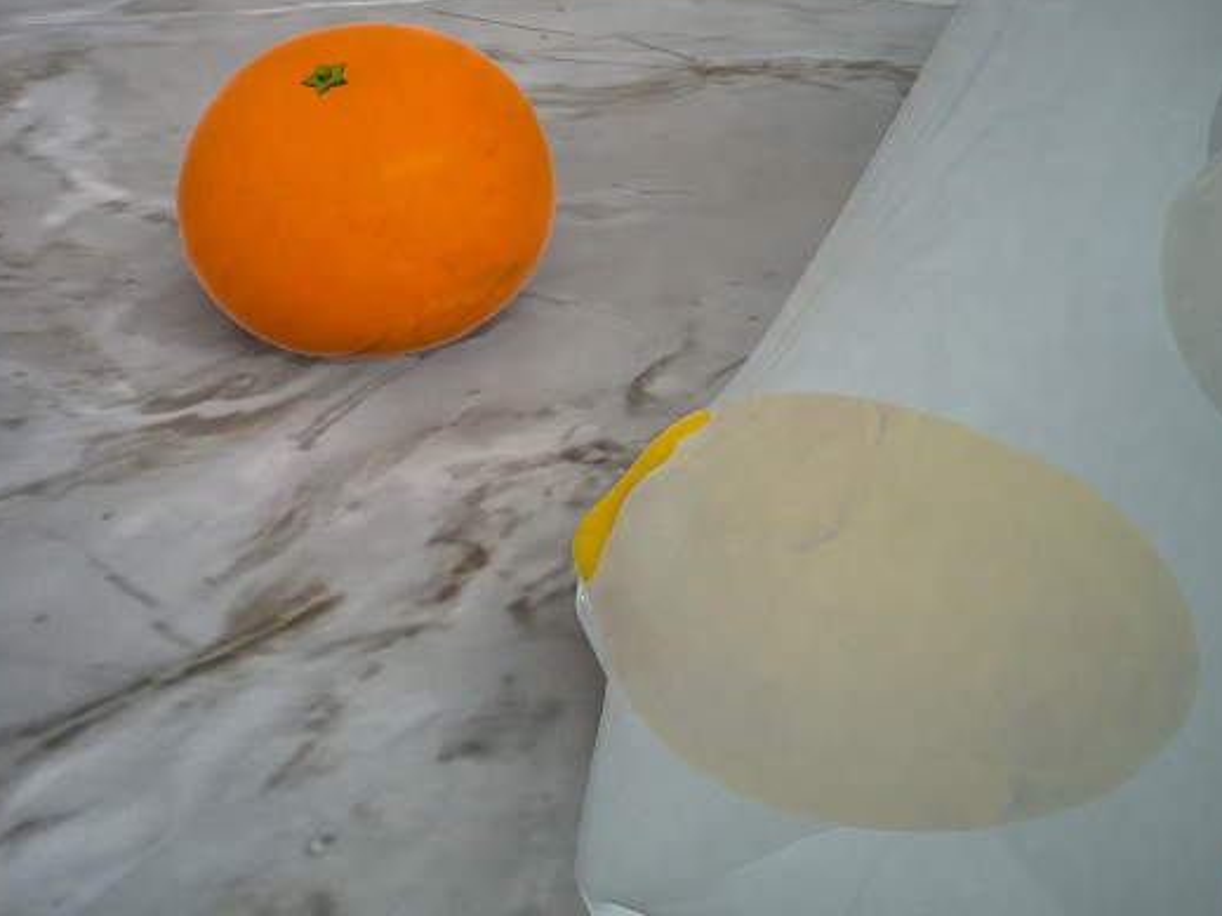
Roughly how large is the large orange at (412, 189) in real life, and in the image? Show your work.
Actual size: about 7.3 cm
Edge pixels: (177, 189), (555, 189)
Apparent size = 555 - 177 = 378 px
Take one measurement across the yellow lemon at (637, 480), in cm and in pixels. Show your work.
Actual size: about 2.4 cm
Edge pixels: (575, 565), (683, 419)
Apparent size = sqrt((683 - 575)^2 + (565 - 419)^2) = 182 px
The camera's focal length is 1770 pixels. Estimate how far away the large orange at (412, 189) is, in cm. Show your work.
Depth = focal length * actual size / apparent size = 1770 * 7.3 / 378 = 34.2 cm
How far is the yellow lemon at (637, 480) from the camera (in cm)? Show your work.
Depth = focal length * actual size / apparent size = 1770 * 2.4 / 182 = 23.3 cm
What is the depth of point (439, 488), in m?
0.30
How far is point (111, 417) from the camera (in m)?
0.33
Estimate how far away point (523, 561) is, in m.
0.29
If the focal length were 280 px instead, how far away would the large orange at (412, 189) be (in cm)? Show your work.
Depth = focal length * actual size / apparent size = 280 * 7.3 / 378 = 5.4 cm
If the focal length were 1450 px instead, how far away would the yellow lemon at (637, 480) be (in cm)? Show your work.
Depth = focal length * actual size / apparent size = 1450 * 2.4 / 182 = 19.1 cm
